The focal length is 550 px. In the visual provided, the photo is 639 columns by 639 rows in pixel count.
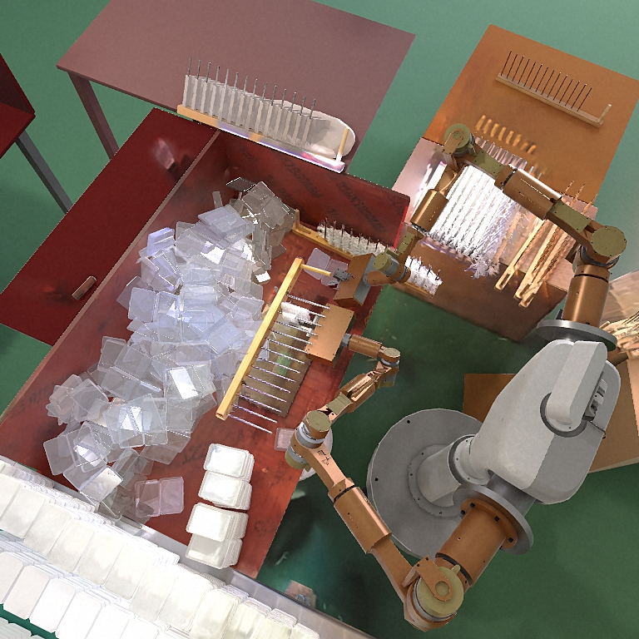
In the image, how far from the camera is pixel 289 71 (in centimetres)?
166.0

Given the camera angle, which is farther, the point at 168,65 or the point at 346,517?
the point at 168,65

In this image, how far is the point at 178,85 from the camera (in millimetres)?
1625

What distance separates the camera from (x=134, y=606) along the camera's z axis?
1.051 m

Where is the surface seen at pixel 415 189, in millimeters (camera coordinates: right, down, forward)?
(386, -523, 2228)

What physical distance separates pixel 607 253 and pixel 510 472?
52.7 centimetres

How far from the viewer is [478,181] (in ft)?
6.914

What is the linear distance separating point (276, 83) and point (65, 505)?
49.54 inches

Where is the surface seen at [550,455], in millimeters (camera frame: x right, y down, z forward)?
(430, 254, 1034)

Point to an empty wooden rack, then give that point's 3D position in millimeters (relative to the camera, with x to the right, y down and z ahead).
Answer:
[548,99], at (1000, -960, 2421)

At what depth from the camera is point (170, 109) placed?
1600mm

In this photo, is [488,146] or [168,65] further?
[488,146]

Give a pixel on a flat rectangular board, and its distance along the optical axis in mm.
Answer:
(265, 389), 1577 mm

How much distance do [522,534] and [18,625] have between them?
1.146 m

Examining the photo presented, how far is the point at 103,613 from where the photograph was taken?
42.93 inches

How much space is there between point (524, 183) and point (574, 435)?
564mm

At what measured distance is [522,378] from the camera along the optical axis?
1.158 m

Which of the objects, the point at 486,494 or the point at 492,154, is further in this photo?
the point at 492,154

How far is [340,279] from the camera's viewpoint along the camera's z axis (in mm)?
1641
